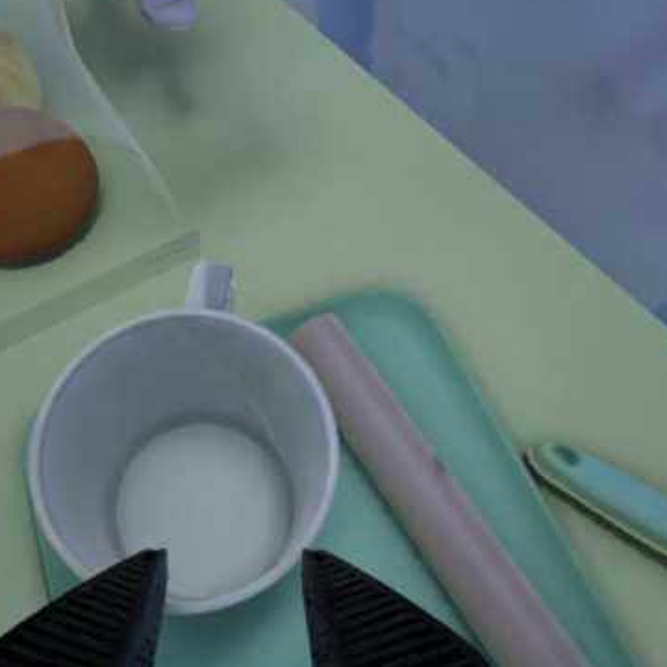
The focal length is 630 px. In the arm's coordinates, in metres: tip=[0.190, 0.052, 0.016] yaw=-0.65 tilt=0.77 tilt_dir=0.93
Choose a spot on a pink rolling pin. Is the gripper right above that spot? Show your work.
Pink rolling pin: pixel (554, 660)
Going straight down, the gripper lands at: (240, 592)
Error right in the picture ≈ 0.119 m
Error up in the picture ≈ -0.024 m
Picture right, in the arm's axes = (cos(yaw), sin(yaw)) = (cos(-0.65), sin(-0.65)) = (0.796, -0.605)
Picture up, in the arm's axes = (-sin(yaw), cos(yaw)) = (0.605, 0.796)
Move = error right × picture right + error up × picture up = 0.119 × (0.796, -0.605) + (-0.024) × (0.605, 0.796) = (0.080, -0.091) m
New position = tip + move = (0.190, 0.052) + (0.080, -0.091) = (0.270, -0.039) m
Length of the move = √(0.080² + (-0.091)²) = 0.121 m
Lined up (within 0.02 m)? 0.121 ≥ 0.02, so no
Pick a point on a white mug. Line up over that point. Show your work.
White mug: pixel (178, 436)
Going straight down, the gripper lands at: (240, 592)
Error right in the picture ≈ -0.031 m
Error up in the picture ≈ 0.072 m
Picture right, in the arm's axes = (cos(yaw), sin(yaw)) = (cos(-0.65), sin(-0.65)) = (0.796, -0.605)
Picture up, in the arm's axes = (-sin(yaw), cos(yaw)) = (0.605, 0.796)
Move = error right × picture right + error up × picture up = -0.031 × (0.796, -0.605) + 0.072 × (0.605, 0.796) = (0.019, 0.076) m
New position = tip + move = (0.190, 0.052) + (0.019, 0.076) = (0.209, 0.128) m
Length of the move = √(0.019² + 0.076²) = 0.078 m
Lined up before moving (within 0.02 m)? 0.078 ≥ 0.02, so no
